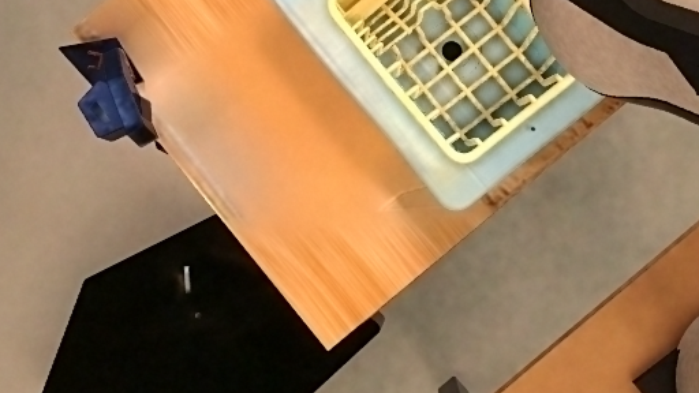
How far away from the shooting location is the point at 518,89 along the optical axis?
848mm

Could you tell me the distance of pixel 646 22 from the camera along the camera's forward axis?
0.43 metres

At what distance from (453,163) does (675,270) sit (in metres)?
0.24

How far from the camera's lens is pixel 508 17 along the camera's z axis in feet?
2.71

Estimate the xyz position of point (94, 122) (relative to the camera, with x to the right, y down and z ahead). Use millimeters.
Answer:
(-223, -65, 839)

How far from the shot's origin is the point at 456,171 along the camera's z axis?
0.80 metres

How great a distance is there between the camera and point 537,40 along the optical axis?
83.4cm

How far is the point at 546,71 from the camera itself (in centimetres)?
85.5

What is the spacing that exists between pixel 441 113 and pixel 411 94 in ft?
0.11

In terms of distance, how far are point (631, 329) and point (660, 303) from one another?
34 mm

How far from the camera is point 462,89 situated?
85.2cm

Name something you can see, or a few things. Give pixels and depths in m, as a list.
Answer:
- blue clamp [130, 113]: 0.834 m

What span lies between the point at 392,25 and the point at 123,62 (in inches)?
9.52

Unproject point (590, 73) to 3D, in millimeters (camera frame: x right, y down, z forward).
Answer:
(116, -60, 489)

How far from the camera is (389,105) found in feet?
2.65
